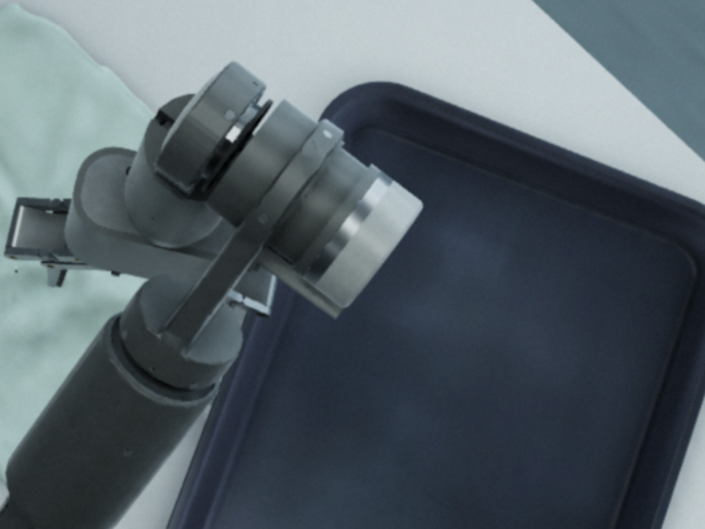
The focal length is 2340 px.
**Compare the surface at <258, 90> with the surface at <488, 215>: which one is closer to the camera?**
the surface at <258, 90>

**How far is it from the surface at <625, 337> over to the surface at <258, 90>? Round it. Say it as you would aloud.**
two feet

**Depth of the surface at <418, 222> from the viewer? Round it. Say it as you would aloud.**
five feet

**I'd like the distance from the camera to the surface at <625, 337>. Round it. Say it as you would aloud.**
five feet

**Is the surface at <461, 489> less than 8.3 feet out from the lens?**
yes

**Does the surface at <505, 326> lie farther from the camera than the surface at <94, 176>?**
yes

